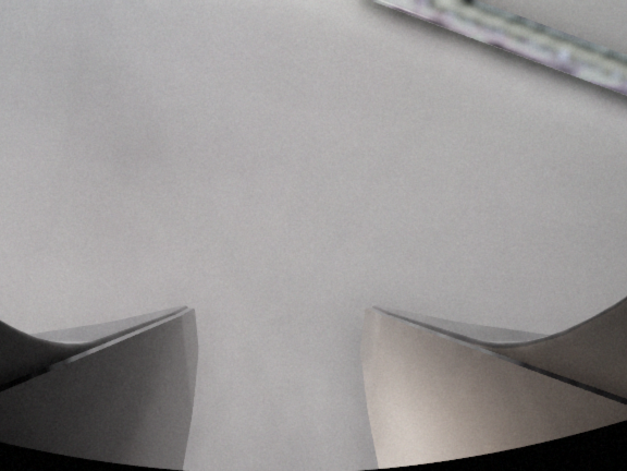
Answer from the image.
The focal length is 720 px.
As for the point at (46, 308) and the point at (621, 350), the farther away is the point at (46, 308).
Taking depth into account, the point at (46, 308) and the point at (408, 296) are 9 cm apart.
In this image, the depth of the point at (163, 36) is roughly 21 cm.
In terms of distance to the camera, between the point at (594, 157) and the point at (149, 338) the larger belongs to the point at (594, 157).
